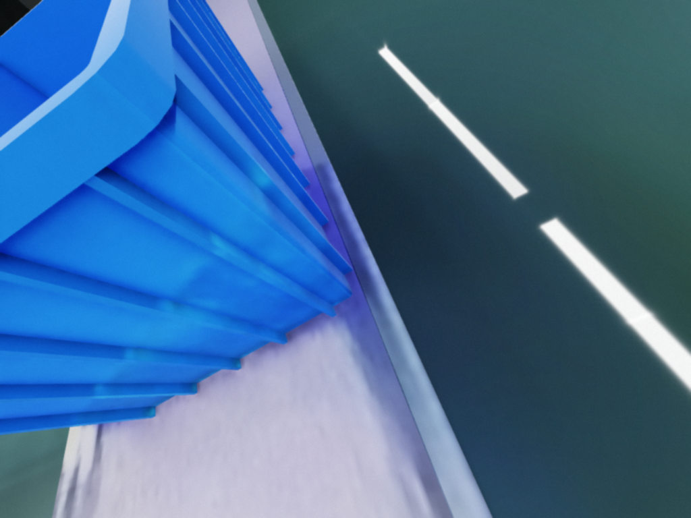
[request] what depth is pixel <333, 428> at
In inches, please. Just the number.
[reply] 7.4
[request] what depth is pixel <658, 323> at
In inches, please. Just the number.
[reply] 5.9
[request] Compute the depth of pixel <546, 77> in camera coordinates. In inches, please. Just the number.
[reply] 9.6
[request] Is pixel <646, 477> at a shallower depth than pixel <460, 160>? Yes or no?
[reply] yes
